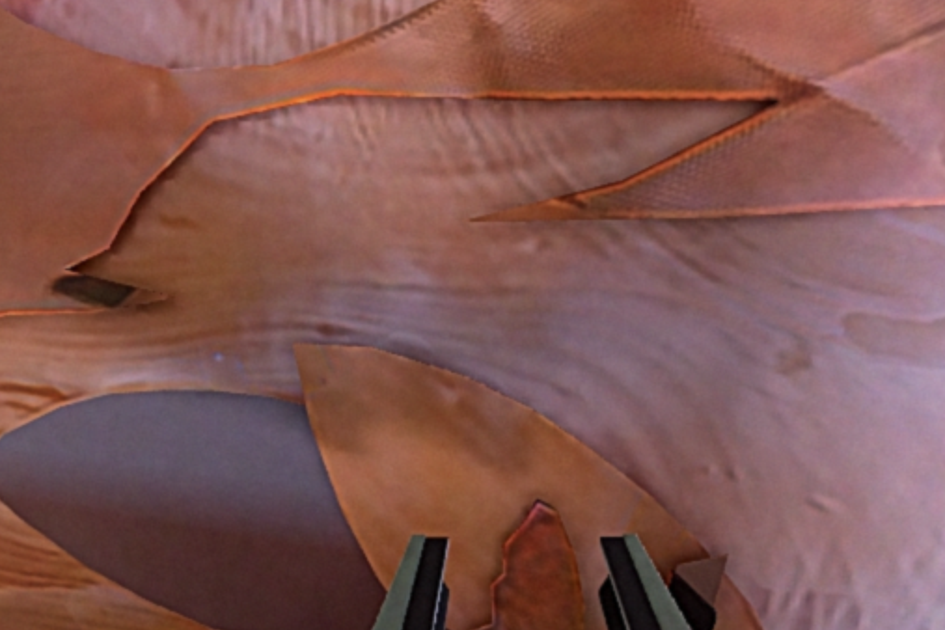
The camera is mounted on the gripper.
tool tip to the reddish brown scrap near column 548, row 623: 0.079 meters
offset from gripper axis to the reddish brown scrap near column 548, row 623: Right by 0.014 meters; down by 0.068 meters
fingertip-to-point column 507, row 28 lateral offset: Left by 0.005 meters
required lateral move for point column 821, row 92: Right
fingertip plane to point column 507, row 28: 0.032 meters
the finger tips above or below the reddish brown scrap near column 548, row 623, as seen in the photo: Above
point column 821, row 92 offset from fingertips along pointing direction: 0.018 meters
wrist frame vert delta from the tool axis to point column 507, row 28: Up by 0.189 meters
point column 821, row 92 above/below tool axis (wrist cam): Up by 0.159 meters
